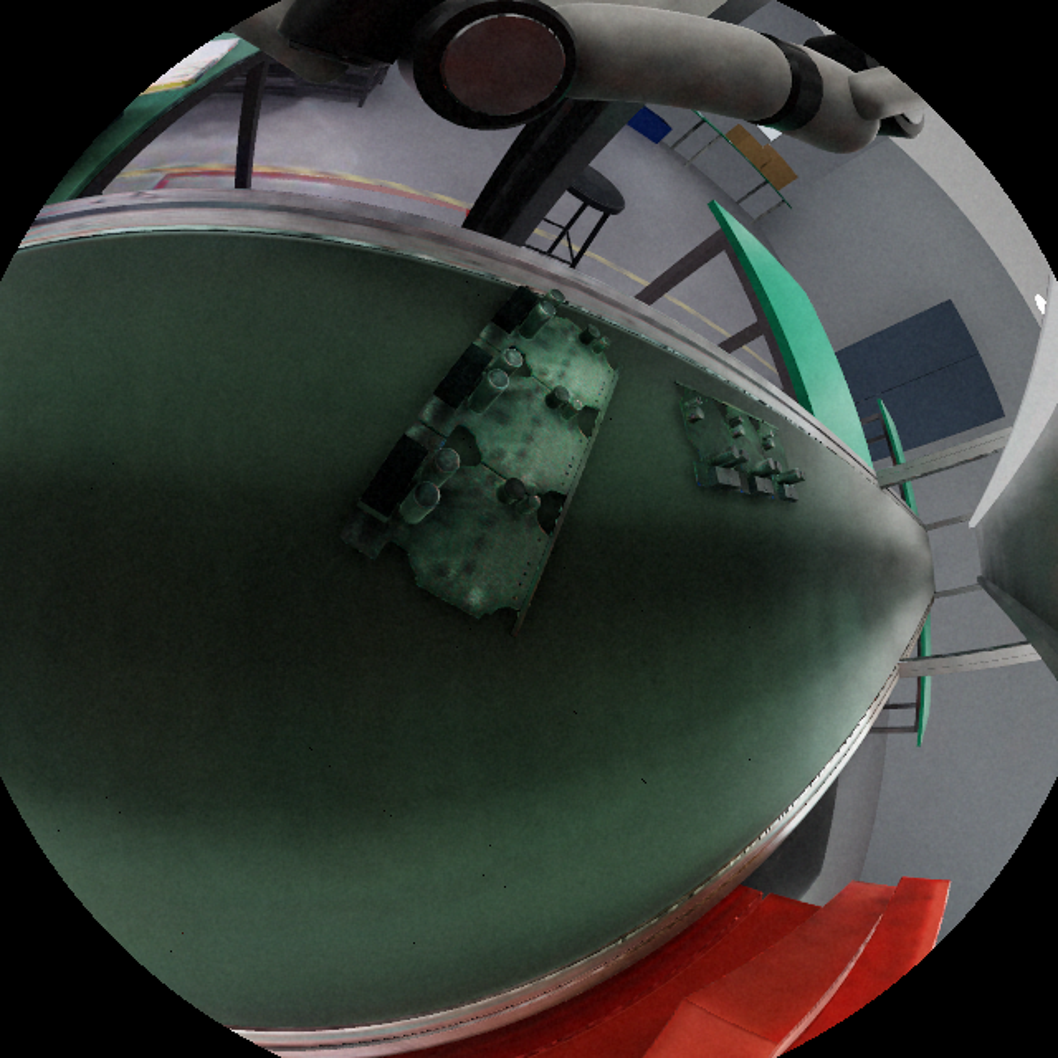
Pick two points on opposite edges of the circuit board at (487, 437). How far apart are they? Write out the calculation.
Real size ≈ 8.1 cm
Edges: (426, 402), (575, 487)
Size in the image = √((575 − 426)² + (487 − 402)²) = 172 px
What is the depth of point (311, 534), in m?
0.13
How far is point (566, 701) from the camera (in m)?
0.17
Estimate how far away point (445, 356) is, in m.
0.18
